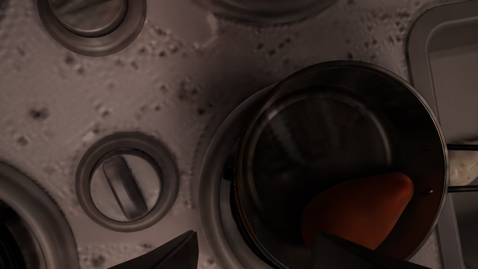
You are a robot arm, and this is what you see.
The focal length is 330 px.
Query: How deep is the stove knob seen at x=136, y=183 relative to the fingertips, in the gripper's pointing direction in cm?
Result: 5.1 centimetres
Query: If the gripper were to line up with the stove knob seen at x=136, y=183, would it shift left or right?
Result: left
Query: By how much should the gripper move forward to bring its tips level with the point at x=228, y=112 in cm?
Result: 8.6 centimetres
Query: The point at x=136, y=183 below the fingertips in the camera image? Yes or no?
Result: no
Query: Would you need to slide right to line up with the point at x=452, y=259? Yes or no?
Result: yes
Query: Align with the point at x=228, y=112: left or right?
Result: left
